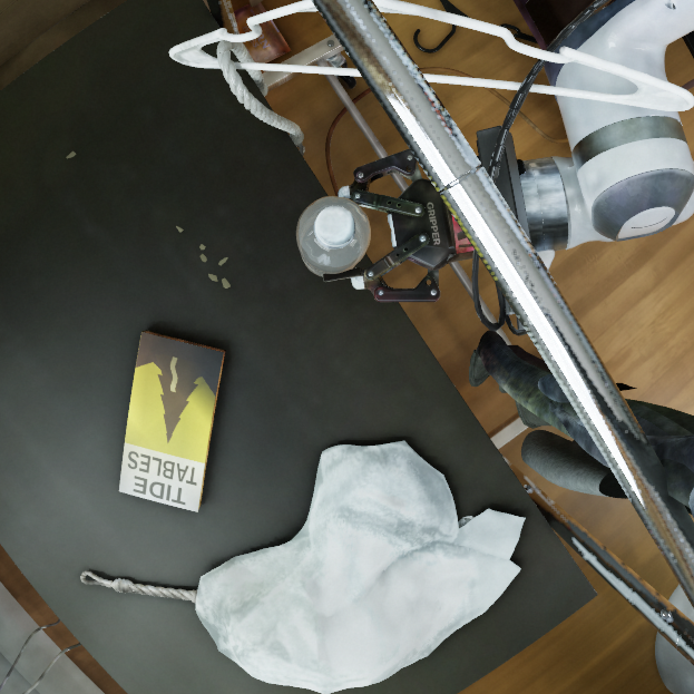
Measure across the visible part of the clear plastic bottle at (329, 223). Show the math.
Physical size ≈ 6.2 cm
Edges: (321, 198), (345, 270)
Size in the image = √((345 − 321)² + (270 − 198)²) = 76 px
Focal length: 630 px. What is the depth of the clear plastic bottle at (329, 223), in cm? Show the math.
Distance from the camera = focal length × physical size / size in the image = 630 × 6.2 / 76 = 51.4 cm
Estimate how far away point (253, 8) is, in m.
1.07
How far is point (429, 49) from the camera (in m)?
1.14
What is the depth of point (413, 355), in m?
0.67
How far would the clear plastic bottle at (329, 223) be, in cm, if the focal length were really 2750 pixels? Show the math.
Distance from the camera = focal length × physical size / size in the image = 2750 × 6.2 / 76 = 224.3 cm
